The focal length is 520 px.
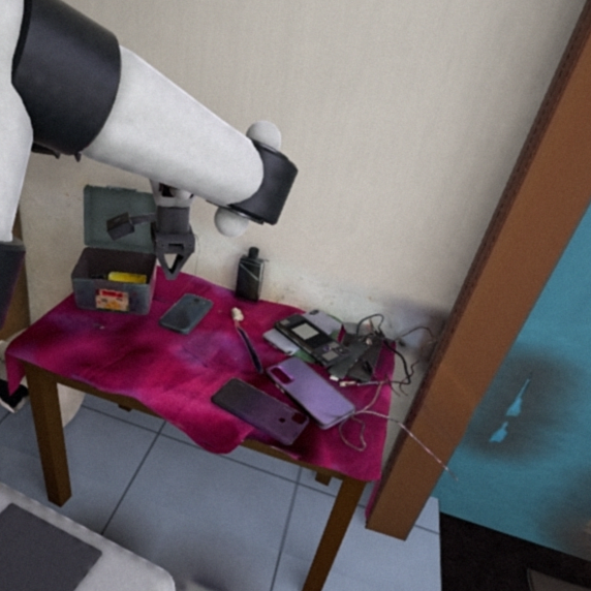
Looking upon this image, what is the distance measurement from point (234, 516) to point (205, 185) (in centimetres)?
94.8

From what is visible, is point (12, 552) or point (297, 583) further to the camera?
point (297, 583)

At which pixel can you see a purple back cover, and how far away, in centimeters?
(240, 393), 86.7 centimeters

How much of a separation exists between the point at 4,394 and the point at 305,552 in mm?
816

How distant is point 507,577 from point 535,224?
2.967 ft

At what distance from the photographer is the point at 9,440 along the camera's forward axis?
122.9cm

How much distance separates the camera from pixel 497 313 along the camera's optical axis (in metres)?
0.85

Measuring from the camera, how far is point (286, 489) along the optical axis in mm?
1258

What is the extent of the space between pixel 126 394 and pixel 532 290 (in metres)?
0.66

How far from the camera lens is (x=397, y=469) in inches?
42.70

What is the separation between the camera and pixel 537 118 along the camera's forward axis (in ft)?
2.70

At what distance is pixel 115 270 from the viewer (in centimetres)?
107.1

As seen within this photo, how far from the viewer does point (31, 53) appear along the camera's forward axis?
0.30 meters

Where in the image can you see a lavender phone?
[315, 400]

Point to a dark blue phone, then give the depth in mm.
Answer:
(185,321), 999 mm

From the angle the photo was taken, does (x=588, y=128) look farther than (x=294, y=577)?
No

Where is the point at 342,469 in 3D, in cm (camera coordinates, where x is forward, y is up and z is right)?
(78.2, -26.6, 7.2)

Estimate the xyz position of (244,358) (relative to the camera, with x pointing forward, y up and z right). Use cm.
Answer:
(96.9, -11.8, -9.6)

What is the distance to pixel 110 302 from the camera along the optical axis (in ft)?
3.22

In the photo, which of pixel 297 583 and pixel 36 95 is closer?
pixel 36 95
